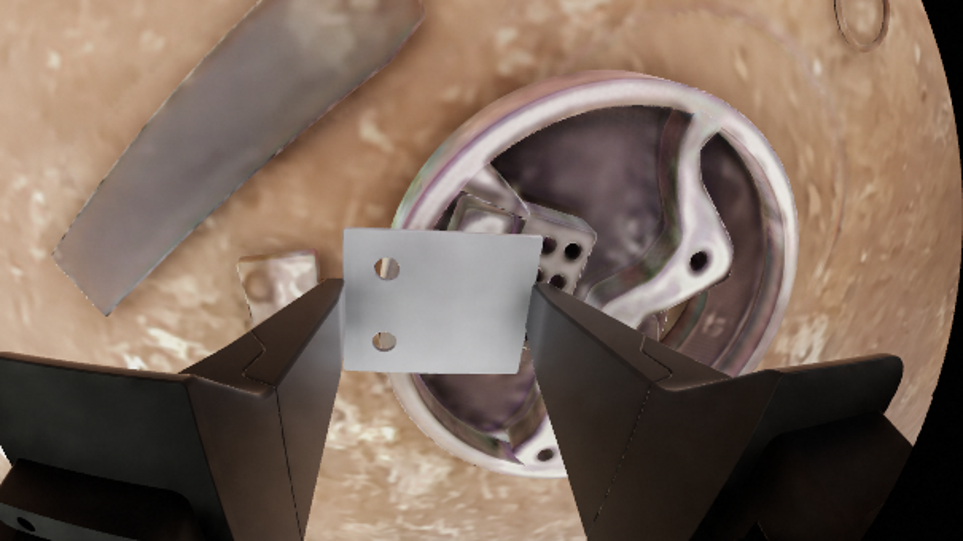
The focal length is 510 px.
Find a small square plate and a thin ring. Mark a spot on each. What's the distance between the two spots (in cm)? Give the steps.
Small square plate: pixel (479, 317), depth ≈ 11.5 cm
Thin ring: pixel (885, 29), depth ≈ 12.8 cm
Gap in the image plane ≈ 20.2 cm
Depth gap = 12.8 - 11.5 = 1.3 cm
Distance = sqrt(gap in the image plane^2 + depth gap^2) = sqrt(20.2^2 + 1.3^2) = 20.2 cm
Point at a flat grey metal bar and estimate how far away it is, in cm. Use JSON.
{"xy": [142, 218], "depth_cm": 14.8}
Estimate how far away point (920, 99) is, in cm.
14.3
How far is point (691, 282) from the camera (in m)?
0.15
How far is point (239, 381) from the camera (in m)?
0.06
